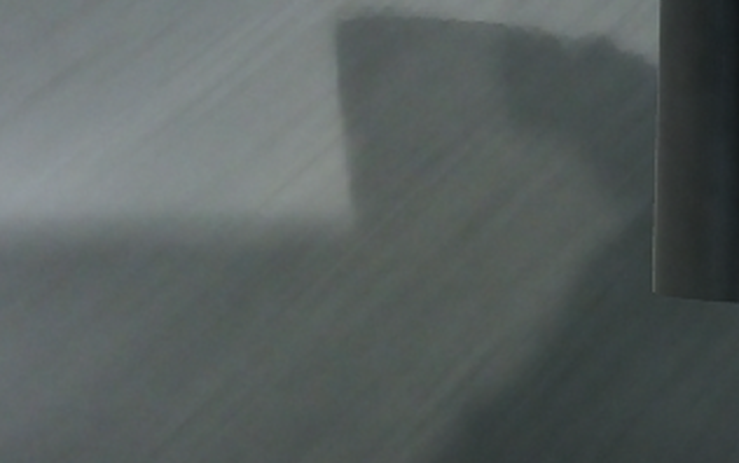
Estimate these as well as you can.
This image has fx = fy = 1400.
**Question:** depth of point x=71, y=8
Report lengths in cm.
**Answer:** Looks like 16.3 centimeters.

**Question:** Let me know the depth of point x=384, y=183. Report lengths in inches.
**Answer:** Somewhere near 6.8 inches.

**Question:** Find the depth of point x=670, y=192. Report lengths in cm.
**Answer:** 11.0 centimeters, roughly.

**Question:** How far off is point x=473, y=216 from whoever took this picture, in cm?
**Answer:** I'd estimate 17.7 centimeters.

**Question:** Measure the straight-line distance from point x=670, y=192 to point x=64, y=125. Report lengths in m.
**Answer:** The distance is about 0.077 meters.

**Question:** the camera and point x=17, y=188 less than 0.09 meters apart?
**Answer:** No

